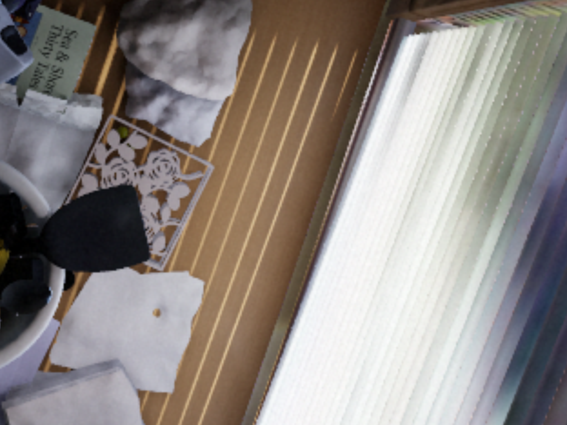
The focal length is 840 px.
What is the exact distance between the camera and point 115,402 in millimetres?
1110

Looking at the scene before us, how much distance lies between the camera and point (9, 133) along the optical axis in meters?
1.04

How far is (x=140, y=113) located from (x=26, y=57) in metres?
0.27

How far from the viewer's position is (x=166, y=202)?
1.10m

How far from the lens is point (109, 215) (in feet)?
3.02

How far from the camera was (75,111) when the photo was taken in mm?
1017

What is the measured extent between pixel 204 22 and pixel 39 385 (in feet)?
1.71

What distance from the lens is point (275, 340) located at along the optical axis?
120.3 centimetres

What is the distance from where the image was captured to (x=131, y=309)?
3.660 feet

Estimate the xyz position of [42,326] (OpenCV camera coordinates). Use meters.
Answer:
(-0.273, 0.128, 0.936)

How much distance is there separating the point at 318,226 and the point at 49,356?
0.41 m

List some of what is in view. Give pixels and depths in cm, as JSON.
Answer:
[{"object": "thin white sheet", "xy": [106, 307], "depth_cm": 110.8}, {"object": "openwork floral panel", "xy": [139, 142], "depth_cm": 105.1}]

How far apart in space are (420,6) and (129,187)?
1.379 ft

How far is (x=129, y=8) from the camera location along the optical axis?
3.347 ft

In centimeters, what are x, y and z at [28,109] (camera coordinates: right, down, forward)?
(-31.9, -12.8, 101.9)
